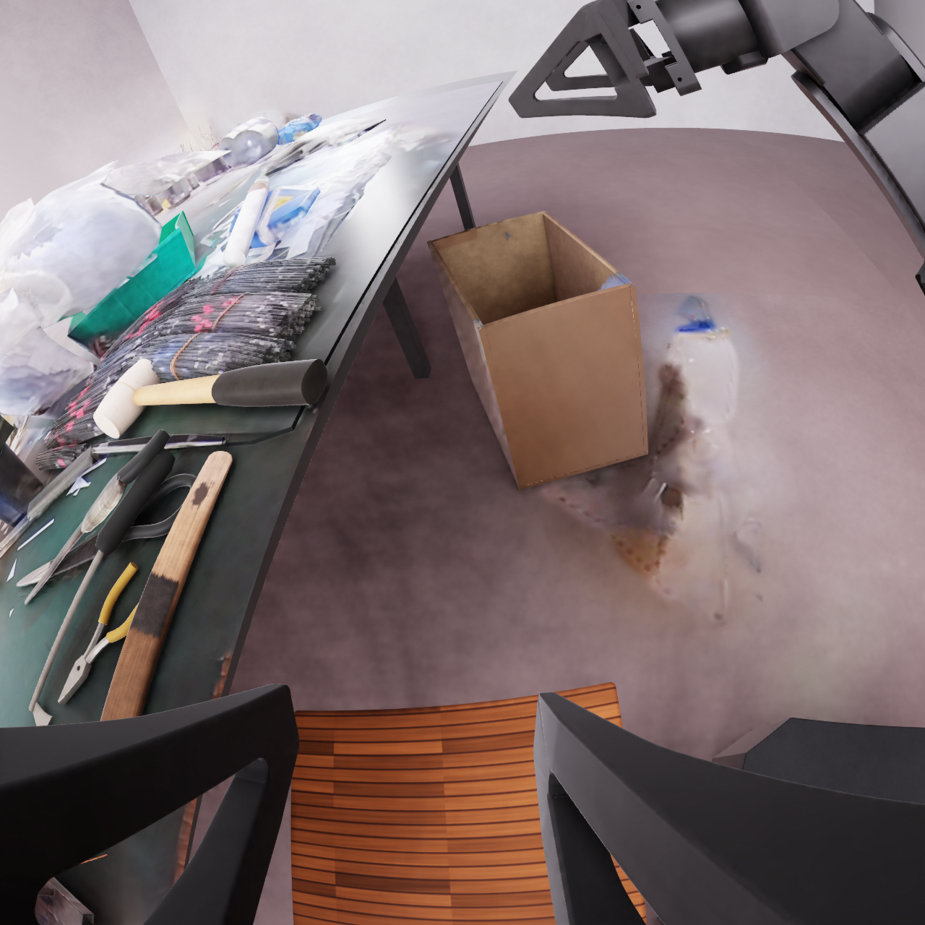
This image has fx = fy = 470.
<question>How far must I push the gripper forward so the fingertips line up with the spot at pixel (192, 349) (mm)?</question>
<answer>341 millimetres</answer>
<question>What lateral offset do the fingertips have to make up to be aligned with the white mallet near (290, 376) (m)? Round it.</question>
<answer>0.12 metres to the left</answer>
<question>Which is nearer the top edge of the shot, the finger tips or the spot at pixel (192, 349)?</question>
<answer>the spot at pixel (192, 349)</answer>
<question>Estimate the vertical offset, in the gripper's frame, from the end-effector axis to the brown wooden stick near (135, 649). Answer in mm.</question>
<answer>89 millimetres down</answer>
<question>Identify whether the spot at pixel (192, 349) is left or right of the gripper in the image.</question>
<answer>left</answer>
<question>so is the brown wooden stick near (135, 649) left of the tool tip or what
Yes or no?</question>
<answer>yes</answer>
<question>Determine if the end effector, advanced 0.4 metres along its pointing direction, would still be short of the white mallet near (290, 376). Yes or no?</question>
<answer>no</answer>
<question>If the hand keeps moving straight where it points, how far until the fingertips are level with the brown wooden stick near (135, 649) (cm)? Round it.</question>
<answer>15 centimetres</answer>
